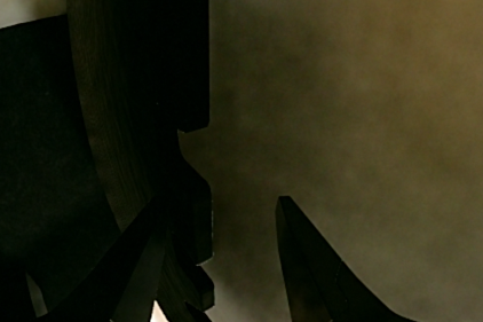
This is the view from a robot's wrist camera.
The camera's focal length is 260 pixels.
Identify whether the spot at column 255, row 261 is left or right of the gripper in the image. -> right
What distance lies between the spot at column 359, row 55 and the tips of the gripper? -> 128 millimetres
How far does the hand have to reach forward to get level with the spot at column 255, row 261? -> 94 millimetres
